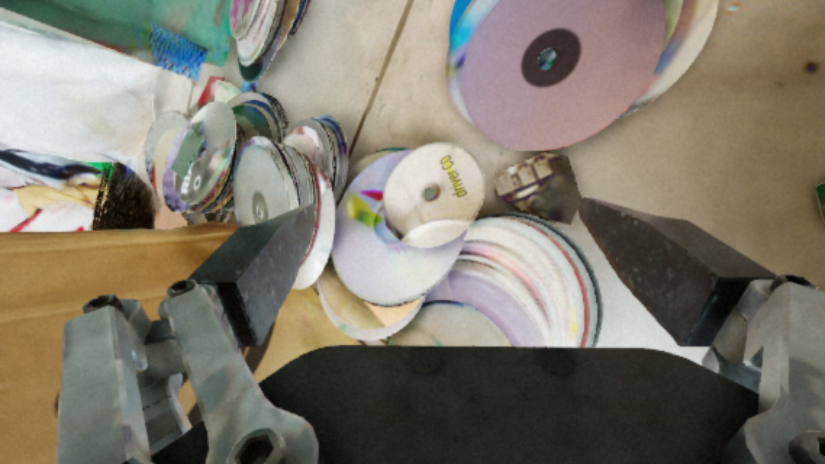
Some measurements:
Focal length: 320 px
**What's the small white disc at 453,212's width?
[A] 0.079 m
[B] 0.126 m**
[A]

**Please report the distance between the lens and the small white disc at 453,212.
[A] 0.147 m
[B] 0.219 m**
[B]

